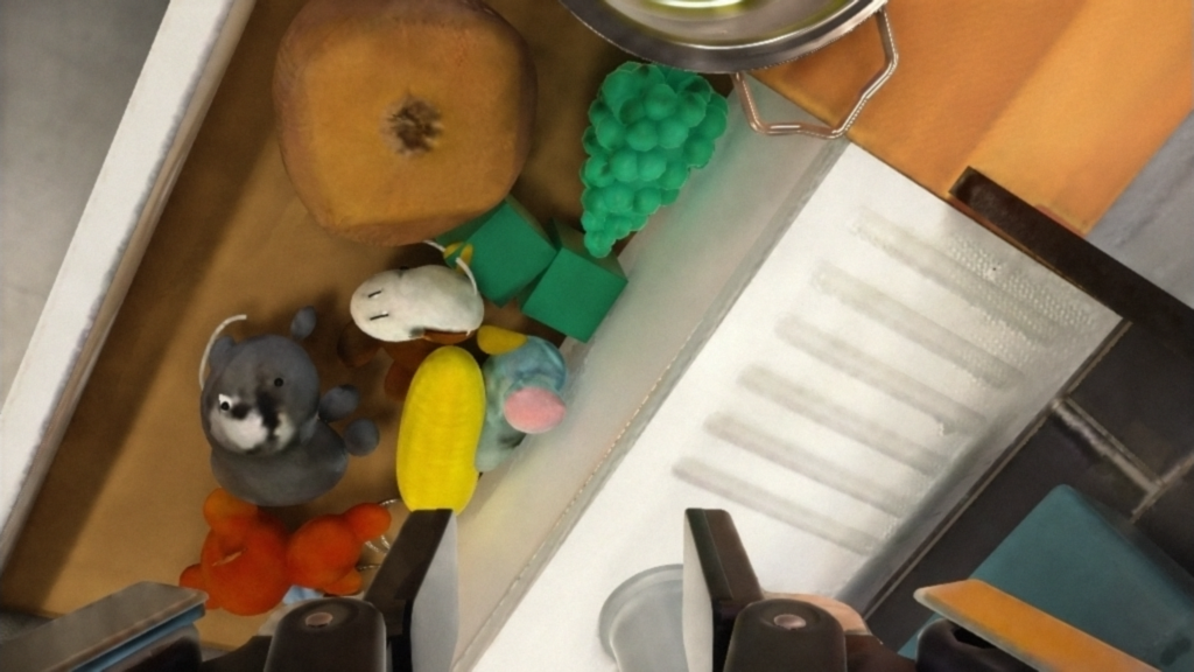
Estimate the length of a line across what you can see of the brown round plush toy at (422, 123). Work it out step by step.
Actual size ≈ 7.4 cm
Endpoints: (275, 123), (535, 123)
Size in pixels = 535 − 275 = 260 px
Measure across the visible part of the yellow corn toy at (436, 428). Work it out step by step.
Actual size ≈ 3.1 cm
Endpoints: (400, 425), (480, 433)
Size in pixels = √((480 − 400)² + (433 − 425)²) = 80 px
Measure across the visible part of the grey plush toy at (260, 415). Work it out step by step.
Actual size ≈ 6.5 cm
Endpoints: (199, 369), (341, 477)
Size in pixels = √((341 − 199)² + (477 − 369)²) = 178 px
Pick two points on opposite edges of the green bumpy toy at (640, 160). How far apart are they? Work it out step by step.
Actual size ≈ 4.1 cm
Endpoints: (588, 117), (679, 193)
Size in pixels = √((679 − 588)² + (193 − 117)²) = 119 px
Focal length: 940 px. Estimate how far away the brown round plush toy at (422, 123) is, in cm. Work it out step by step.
Distance from the camera = focal length × actual size ÷ size in pixels = 940 × 7.4 ÷ 260 = 26.8 cm
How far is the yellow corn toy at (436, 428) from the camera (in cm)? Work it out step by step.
Distance from the camera = focal length × actual size ÷ size in pixels = 940 × 3.1 ÷ 80 = 36.4 cm
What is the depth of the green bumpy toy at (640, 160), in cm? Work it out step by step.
Distance from the camera = focal length × actual size ÷ size in pixels = 940 × 4.1 ÷ 119 = 32.4 cm
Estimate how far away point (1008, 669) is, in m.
0.090
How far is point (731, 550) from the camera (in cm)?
12.8
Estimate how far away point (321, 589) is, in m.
0.383
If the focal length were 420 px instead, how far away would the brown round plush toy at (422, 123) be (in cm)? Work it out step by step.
Distance from the camera = focal length × actual size ÷ size in pixels = 420 × 7.4 ÷ 260 = 12.0 cm
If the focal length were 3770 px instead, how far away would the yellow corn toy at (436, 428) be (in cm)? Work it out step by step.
Distance from the camera = focal length × actual size ÷ size in pixels = 3770 × 3.1 ÷ 80 = 146.1 cm
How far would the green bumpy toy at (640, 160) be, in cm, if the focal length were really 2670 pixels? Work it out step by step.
Distance from the camera = focal length × actual size ÷ size in pixels = 2670 × 4.1 ÷ 119 = 92.0 cm
